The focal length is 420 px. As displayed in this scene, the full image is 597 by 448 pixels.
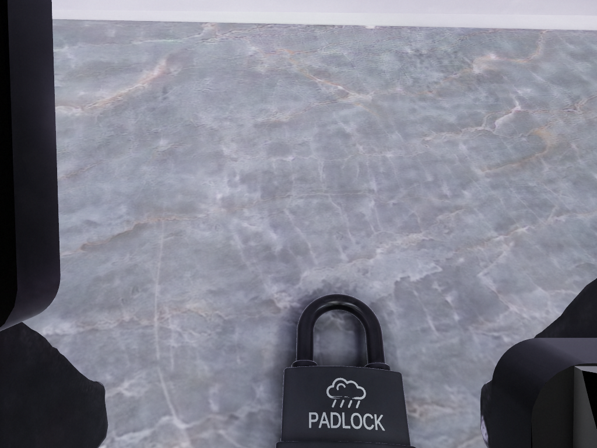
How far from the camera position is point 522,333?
0.727 feet

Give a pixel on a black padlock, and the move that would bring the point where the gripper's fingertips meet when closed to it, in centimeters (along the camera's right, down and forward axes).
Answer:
(334, 402), offset (1.6, 3.7, 7.4)

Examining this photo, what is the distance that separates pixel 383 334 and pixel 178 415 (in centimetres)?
10.8

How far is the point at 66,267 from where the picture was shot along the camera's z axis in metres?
0.231

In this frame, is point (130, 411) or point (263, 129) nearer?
point (130, 411)

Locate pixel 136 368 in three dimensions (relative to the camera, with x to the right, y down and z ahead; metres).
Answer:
(-0.079, 0.070, 0.202)

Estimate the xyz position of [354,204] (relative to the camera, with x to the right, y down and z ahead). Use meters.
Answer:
(0.035, -0.012, 0.264)

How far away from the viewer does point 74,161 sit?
273 mm

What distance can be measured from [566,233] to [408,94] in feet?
0.489

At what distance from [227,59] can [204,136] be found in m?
0.088

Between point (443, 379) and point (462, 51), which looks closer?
point (443, 379)

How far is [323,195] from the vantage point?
0.267m

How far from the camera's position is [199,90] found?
318 millimetres

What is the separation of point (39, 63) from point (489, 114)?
34.7 cm

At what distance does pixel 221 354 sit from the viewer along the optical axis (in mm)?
208

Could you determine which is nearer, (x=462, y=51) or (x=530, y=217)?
(x=530, y=217)

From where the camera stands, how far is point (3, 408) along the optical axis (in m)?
0.065

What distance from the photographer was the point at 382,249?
24.6cm
